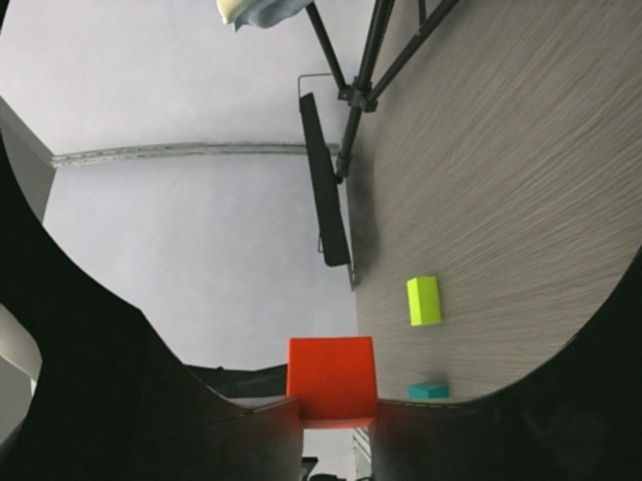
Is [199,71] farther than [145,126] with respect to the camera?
No

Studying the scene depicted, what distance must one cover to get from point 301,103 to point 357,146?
150 millimetres

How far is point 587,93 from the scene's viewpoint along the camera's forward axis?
0.384 ft

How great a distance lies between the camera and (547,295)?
0.537 ft

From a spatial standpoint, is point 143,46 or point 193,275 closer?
point 143,46

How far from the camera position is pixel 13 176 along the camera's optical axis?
0.031 ft

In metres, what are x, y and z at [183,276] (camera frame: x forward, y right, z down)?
(0.706, -0.342, 0.088)

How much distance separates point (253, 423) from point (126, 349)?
21 millimetres

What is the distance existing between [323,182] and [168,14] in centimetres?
43.1

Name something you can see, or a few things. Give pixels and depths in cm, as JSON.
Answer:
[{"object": "red-orange block", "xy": [331, 371], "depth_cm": 8.1}, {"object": "lime green block", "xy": [426, 304], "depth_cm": 30.7}]

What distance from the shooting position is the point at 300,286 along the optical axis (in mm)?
744

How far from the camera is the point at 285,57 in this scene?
0.54m

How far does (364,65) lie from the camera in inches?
13.79

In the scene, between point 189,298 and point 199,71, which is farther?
point 189,298

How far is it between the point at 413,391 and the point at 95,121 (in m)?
0.91

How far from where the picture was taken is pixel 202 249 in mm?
734

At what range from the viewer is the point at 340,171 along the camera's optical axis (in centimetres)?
49.9

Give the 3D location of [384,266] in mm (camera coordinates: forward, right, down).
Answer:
(483, 102, 41)
